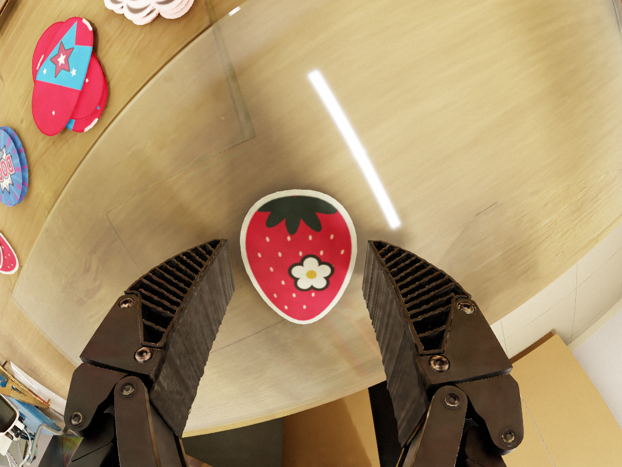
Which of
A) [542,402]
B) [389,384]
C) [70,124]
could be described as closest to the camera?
[389,384]

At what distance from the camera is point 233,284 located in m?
0.12

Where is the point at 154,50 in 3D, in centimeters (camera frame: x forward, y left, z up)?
(9.0, 6.5, 7.6)

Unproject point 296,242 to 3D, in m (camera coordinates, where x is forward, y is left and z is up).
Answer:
(0.122, 0.006, -0.004)

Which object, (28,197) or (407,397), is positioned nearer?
(407,397)

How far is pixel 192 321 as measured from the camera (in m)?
0.08

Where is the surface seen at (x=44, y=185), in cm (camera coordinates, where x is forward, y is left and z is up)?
(11.3, 15.2, 2.8)

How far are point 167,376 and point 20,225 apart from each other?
178 mm

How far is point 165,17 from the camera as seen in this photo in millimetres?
84

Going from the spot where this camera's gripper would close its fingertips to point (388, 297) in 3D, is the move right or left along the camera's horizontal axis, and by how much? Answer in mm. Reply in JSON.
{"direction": "right", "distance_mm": 30}

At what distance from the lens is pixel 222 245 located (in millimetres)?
111

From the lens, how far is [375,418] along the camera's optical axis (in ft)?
1.25

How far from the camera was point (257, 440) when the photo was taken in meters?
0.94

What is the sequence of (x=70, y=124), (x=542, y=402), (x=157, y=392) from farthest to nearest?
(x=542, y=402)
(x=70, y=124)
(x=157, y=392)

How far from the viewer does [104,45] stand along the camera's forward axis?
0.09 meters

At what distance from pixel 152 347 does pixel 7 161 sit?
0.16 metres

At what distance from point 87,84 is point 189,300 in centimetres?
10.9

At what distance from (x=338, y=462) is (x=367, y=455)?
12.3 centimetres

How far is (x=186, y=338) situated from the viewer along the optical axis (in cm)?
7.4

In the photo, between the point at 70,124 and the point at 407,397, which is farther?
the point at 70,124

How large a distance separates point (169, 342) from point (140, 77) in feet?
0.34

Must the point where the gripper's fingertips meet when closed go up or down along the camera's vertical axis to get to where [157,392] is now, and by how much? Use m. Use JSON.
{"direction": "down", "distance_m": 0.025}

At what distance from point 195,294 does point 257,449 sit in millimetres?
1185

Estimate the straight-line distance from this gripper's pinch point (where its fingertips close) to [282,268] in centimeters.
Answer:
0.9

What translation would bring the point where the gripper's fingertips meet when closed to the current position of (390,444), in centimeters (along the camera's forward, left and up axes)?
(20.4, -12.0, -29.1)

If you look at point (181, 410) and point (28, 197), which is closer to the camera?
point (181, 410)

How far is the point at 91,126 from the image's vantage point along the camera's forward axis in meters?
0.10
